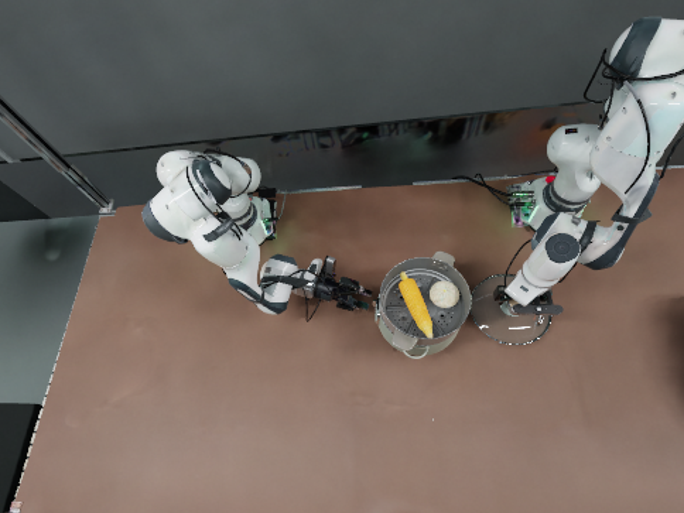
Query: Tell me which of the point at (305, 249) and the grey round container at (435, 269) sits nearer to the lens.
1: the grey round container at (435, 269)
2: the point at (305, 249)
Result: 1
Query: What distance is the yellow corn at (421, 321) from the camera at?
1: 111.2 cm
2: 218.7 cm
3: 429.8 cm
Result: 1
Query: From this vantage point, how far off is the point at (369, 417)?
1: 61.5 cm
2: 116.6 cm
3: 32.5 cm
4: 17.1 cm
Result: 2
